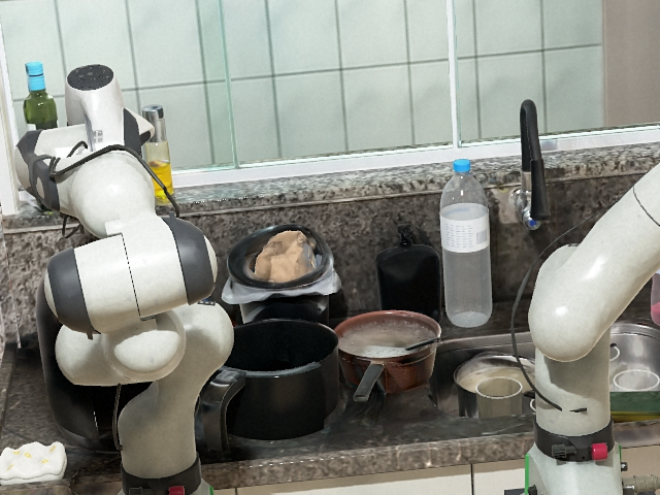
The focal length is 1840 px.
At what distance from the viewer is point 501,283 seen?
11.573 ft

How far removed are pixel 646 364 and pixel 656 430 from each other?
0.425 m

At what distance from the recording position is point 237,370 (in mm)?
3046

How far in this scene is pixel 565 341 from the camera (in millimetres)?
2569

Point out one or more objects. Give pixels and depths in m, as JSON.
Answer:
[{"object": "copper red saucepan", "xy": [377, 362], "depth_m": 3.177}, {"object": "black faucet spout", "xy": [532, 160], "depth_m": 3.205}, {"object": "black cooking container", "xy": [275, 388], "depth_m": 3.038}, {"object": "clear water bottle", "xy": [455, 204], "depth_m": 3.351}]

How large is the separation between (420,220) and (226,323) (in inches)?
35.37

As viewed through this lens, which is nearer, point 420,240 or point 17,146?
point 17,146

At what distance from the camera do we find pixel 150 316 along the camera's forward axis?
236.5cm

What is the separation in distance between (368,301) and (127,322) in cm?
123.0

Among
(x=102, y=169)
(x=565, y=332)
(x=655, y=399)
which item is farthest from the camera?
(x=655, y=399)

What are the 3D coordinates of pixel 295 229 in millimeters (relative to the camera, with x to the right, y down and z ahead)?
(-64, -34, 3426)

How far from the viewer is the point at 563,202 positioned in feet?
11.399

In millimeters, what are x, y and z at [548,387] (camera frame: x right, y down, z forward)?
(320, 205, 2698)

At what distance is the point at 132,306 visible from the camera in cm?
230.8

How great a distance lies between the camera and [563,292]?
258.2 centimetres

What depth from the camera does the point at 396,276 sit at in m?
3.410

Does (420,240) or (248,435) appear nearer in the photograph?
(248,435)
